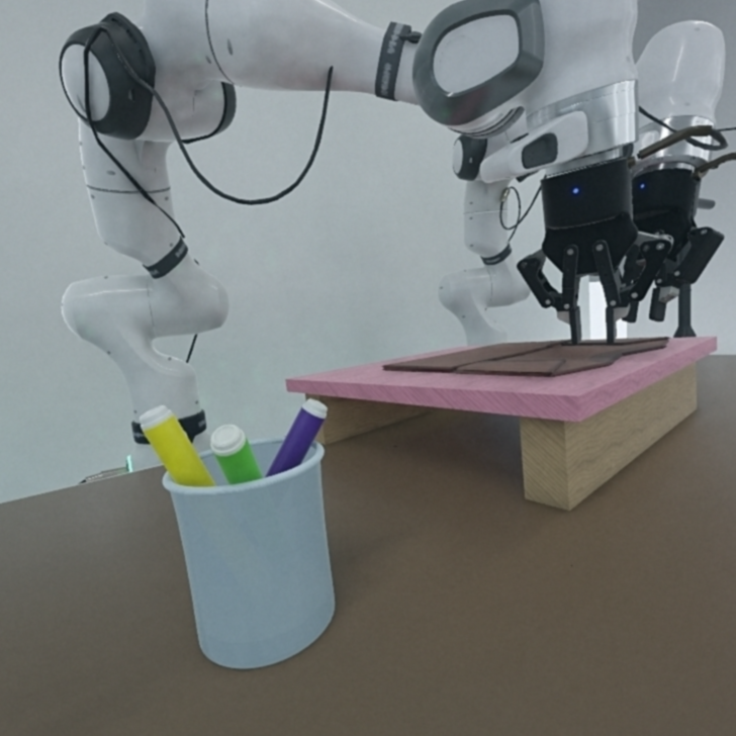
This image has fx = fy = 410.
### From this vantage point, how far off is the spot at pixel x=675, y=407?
53.7 centimeters.

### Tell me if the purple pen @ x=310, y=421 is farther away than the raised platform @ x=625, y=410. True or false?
False.

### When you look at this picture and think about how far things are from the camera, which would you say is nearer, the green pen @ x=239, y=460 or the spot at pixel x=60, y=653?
The green pen @ x=239, y=460.

